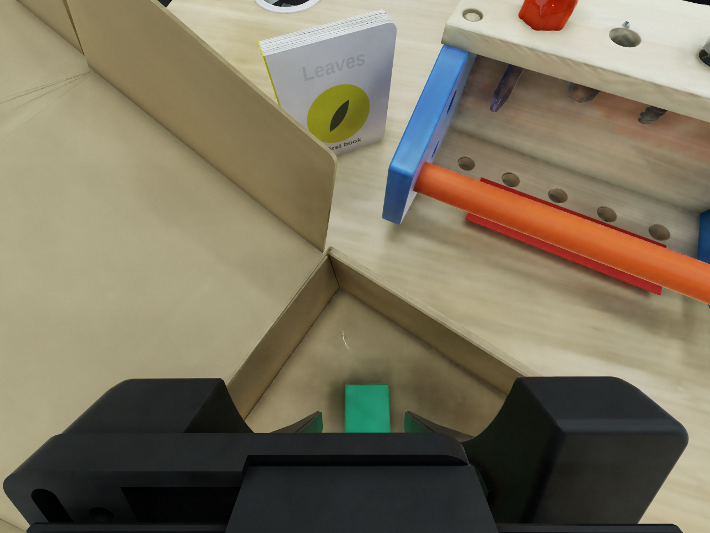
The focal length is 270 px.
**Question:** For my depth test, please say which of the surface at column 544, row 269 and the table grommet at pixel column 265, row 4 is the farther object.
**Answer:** the table grommet at pixel column 265, row 4

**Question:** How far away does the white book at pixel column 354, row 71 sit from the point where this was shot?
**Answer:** 0.191 meters

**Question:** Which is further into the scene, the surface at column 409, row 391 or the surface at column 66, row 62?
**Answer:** the surface at column 409, row 391

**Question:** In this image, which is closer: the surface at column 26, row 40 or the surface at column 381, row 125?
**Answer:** the surface at column 26, row 40

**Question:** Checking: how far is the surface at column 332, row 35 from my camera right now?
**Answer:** 0.168 meters

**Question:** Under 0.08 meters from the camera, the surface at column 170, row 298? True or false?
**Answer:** false

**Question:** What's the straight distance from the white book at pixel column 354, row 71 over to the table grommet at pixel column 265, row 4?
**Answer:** 0.267 meters

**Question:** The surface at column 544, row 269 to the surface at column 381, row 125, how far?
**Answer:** 0.186 meters

